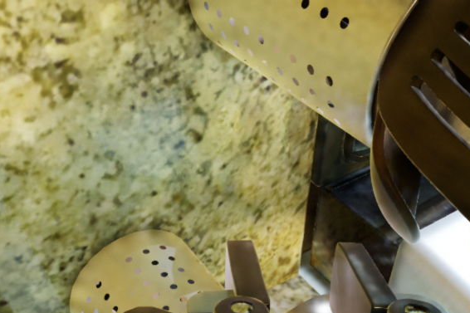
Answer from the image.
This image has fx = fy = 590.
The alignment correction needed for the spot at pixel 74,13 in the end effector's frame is 10.3 centimeters left and 6.6 centimeters up.
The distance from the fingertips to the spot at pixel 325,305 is 14.4 centimeters.
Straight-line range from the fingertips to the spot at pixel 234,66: 31.6 centimeters.
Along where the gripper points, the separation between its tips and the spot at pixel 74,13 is 23.3 centimeters.
